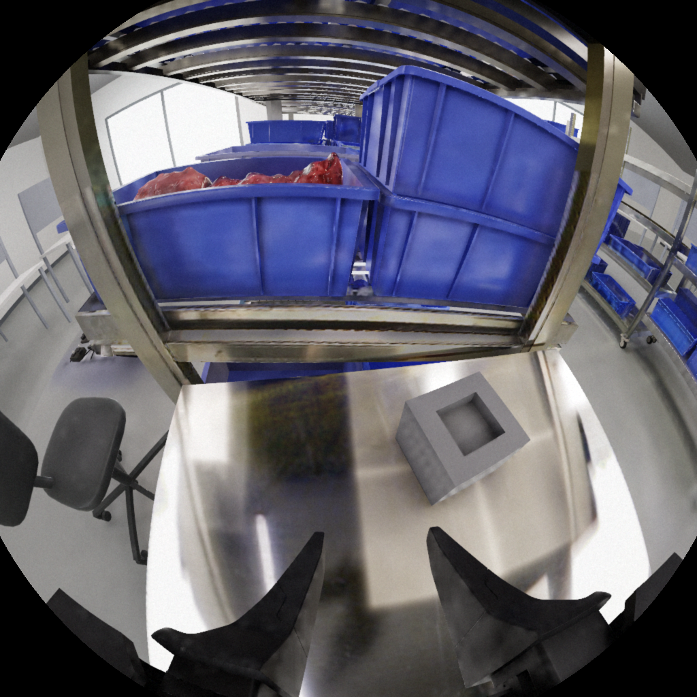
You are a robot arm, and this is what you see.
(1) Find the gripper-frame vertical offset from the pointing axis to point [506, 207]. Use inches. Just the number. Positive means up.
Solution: 9.8
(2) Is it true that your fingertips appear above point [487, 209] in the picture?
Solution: no
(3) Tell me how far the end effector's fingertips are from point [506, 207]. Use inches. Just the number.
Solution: 16.7
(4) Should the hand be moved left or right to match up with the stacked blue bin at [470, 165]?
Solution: right
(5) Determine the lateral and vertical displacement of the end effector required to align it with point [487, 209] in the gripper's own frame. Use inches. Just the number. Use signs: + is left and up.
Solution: (-7.3, 9.4)
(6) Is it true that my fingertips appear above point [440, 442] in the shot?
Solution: no
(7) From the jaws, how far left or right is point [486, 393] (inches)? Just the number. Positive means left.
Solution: -4.8
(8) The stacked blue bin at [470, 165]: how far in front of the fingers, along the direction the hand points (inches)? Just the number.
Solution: 8.9
